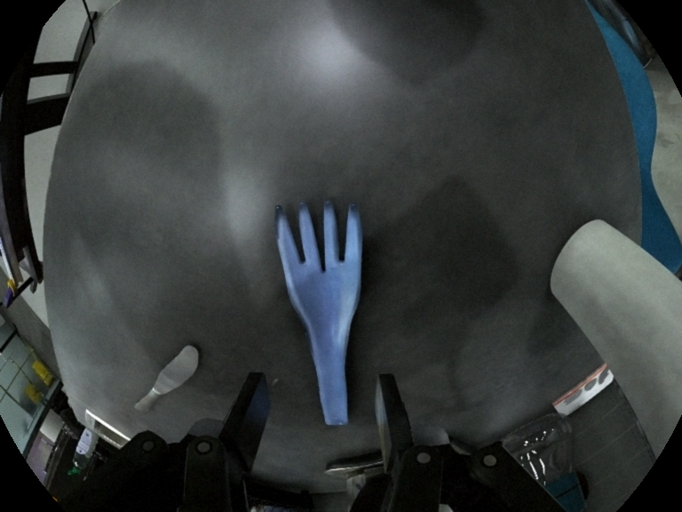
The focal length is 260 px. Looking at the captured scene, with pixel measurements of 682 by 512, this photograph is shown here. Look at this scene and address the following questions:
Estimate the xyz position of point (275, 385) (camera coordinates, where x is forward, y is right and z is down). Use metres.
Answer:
(0.147, -0.041, 0.082)

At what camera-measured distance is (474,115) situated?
0.070 metres

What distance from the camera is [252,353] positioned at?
130 millimetres

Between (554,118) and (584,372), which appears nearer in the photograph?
(554,118)

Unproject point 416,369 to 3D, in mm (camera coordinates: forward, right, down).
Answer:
(137, 44, 66)

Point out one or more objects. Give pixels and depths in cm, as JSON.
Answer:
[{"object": "blue utensil", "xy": [311, 294], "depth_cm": 10.2}, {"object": "white picture card", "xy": [569, 397], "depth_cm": 19.5}, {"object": "thin utensil", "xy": [183, 364], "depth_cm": 13.7}]

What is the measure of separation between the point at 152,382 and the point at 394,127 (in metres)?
0.252

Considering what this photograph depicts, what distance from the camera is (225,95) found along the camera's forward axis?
67 millimetres

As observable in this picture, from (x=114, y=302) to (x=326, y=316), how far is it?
0.135m

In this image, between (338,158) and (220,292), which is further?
(220,292)

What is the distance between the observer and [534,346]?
0.133 metres

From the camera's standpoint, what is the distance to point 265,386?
9.6cm

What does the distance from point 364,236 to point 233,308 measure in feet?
0.226

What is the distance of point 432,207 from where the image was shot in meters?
0.087

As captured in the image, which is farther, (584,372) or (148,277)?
(584,372)

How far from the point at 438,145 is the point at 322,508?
0.710 metres

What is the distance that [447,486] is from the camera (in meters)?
0.047

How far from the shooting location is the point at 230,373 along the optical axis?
143mm
